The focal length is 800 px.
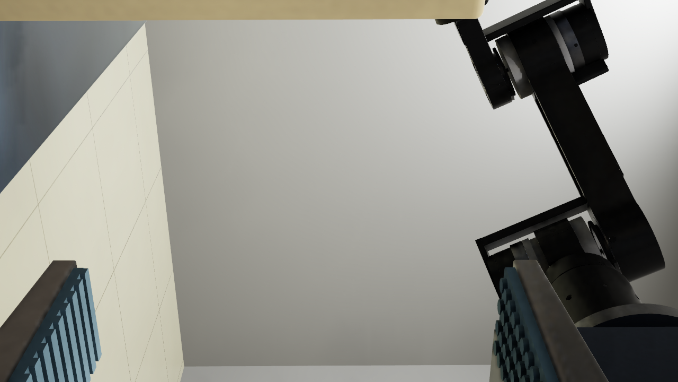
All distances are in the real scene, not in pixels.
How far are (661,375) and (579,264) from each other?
0.241 m

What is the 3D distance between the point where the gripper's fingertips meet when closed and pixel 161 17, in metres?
0.119

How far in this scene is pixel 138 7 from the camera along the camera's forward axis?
25.8cm

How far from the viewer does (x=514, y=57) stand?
36.73 inches

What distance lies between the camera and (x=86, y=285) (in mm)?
164

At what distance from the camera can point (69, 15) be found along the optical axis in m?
0.260

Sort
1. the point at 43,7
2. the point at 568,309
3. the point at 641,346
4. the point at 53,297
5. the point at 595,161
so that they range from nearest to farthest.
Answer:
the point at 53,297
the point at 43,7
the point at 641,346
the point at 568,309
the point at 595,161

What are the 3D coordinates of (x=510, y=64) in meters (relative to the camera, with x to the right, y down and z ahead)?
(0.199, -0.147, 0.934)

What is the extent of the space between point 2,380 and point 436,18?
0.180 meters

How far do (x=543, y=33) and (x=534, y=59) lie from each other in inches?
1.25

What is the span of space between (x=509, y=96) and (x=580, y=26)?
0.367 ft

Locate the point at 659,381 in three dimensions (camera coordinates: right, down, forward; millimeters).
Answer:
(230, 136, 577)

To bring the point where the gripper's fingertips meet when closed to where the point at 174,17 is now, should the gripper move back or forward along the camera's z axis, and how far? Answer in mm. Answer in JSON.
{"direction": "forward", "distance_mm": 78}

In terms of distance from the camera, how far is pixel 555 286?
2.637ft

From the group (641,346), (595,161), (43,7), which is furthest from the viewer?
(595,161)

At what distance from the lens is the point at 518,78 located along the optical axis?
93.6cm

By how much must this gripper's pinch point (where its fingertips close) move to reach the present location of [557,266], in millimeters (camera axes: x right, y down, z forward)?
(235, 59, 647)

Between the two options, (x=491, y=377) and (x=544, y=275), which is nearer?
(x=544, y=275)

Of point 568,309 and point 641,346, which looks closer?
point 641,346

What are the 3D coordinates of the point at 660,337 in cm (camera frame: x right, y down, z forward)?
(25.0, 11.3, 62.5)

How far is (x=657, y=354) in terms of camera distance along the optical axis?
0.605m

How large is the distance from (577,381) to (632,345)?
526mm

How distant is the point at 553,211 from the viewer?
89.5cm

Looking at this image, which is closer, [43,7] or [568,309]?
[43,7]

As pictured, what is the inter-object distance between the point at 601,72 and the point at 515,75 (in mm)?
100

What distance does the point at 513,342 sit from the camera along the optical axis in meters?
0.155

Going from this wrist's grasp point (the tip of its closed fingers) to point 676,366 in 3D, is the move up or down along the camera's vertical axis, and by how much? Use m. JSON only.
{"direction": "down", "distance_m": 0.110}
